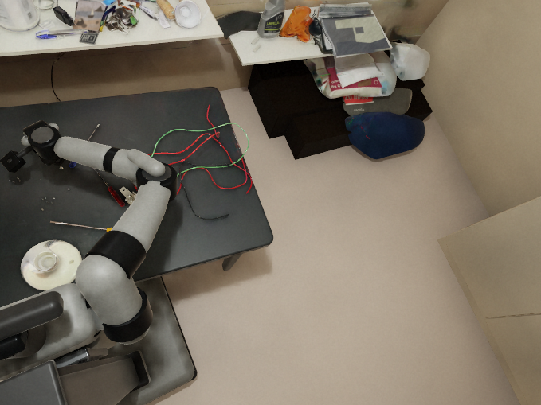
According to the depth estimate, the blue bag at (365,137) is 210 centimeters from the camera.
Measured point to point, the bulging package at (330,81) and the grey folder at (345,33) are 27 centimeters apart.
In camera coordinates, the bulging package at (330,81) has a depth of 201 centimeters.
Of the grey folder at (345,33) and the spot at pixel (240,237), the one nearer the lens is the spot at pixel (240,237).
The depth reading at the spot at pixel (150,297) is 163 centimeters.
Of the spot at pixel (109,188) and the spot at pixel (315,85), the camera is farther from the spot at pixel (315,85).
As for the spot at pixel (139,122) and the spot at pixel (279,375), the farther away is the spot at pixel (279,375).
